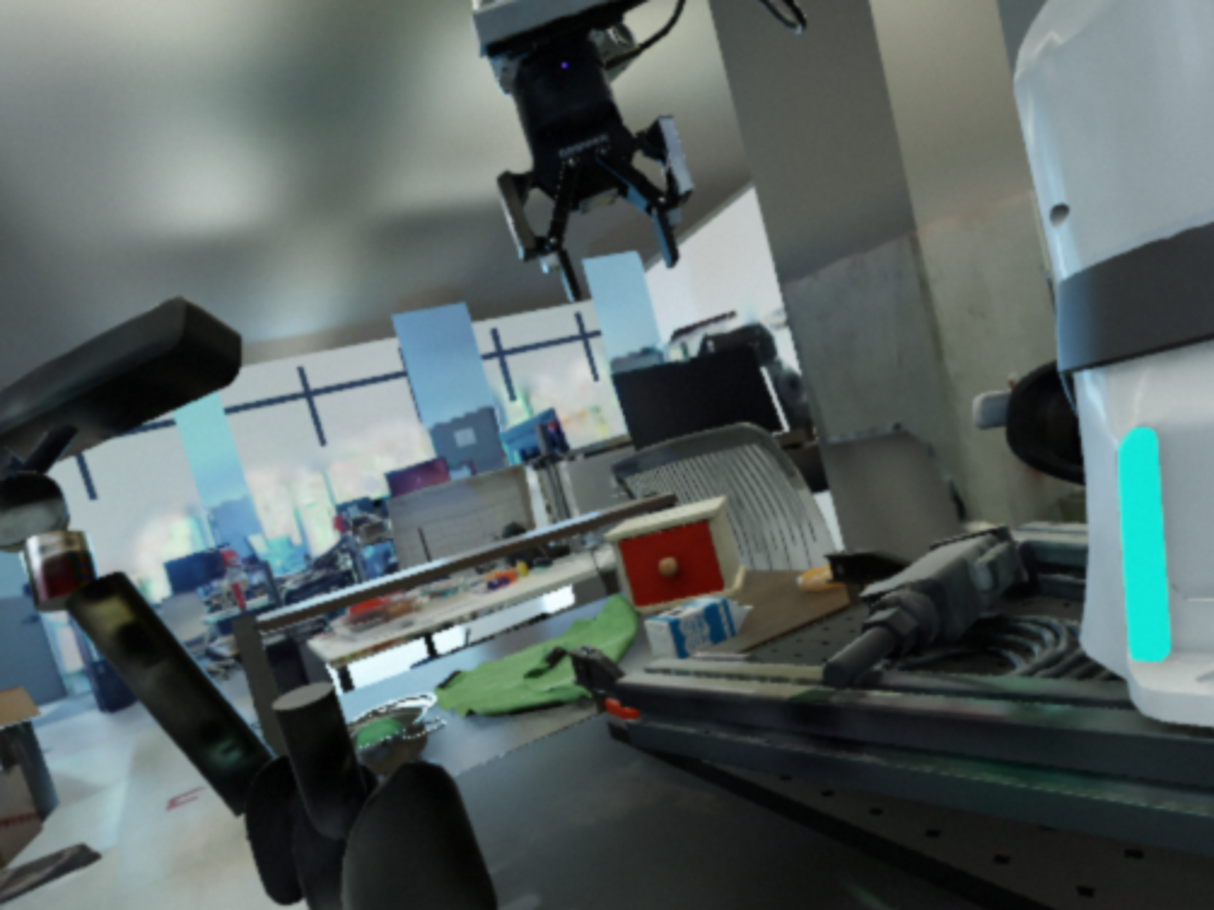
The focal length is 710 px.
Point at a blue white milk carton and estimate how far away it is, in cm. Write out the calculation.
Pixel: (676, 640)
Opposite edges: (652, 645), (745, 606)
Size in pixels = √((745 - 652)² + (645 - 606)²) = 101 px
True size ≈ 10.3 cm
Distance = focal length × true size / size in pixels = 710 × 10.3 / 101 = 72.4 cm
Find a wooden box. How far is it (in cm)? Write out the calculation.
Pixel: (703, 556)
Opposite edges: (618, 573), (733, 544)
Size in pixels = √((733 - 618)² + (573 - 544)²) = 119 px
True size ≈ 15.3 cm
Distance = focal length × true size / size in pixels = 710 × 15.3 / 119 = 91.3 cm
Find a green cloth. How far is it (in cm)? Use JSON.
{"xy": [619, 621], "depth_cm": 81.4}
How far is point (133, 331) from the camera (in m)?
0.297
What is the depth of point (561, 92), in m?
0.515
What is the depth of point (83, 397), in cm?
30.7
